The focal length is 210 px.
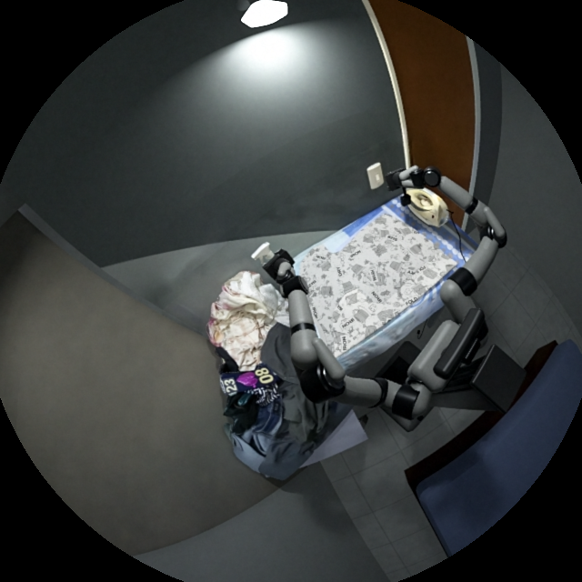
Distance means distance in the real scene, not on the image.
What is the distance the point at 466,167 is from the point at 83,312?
2.125 meters

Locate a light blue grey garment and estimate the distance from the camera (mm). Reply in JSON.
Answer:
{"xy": [251, 446], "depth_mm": 702}

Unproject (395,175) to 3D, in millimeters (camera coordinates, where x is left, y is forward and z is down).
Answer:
(-382, 640, -426)

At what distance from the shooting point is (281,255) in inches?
29.17

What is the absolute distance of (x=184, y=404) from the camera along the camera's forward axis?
0.650 meters

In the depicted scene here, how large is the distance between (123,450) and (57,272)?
56.4 cm

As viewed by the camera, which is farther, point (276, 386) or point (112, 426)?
point (276, 386)

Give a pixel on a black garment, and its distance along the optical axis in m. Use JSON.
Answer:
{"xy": [242, 401], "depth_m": 0.724}

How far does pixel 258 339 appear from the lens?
2.890 feet

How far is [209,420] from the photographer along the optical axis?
27.89 inches

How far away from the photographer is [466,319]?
35.3 cm

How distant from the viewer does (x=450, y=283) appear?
479mm

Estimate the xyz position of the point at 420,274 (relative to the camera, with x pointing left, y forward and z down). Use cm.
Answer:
(-48.9, 70.3, -6.4)

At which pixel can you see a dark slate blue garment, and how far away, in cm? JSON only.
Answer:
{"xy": [285, 462], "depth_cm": 66.5}

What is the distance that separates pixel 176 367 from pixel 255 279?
50.3cm

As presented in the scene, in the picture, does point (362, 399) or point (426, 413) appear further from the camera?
point (426, 413)

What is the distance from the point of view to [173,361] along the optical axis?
2.457 feet

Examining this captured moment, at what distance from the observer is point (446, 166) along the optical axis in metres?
0.887

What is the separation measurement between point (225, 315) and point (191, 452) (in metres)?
0.598

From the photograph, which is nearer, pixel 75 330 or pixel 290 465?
pixel 75 330
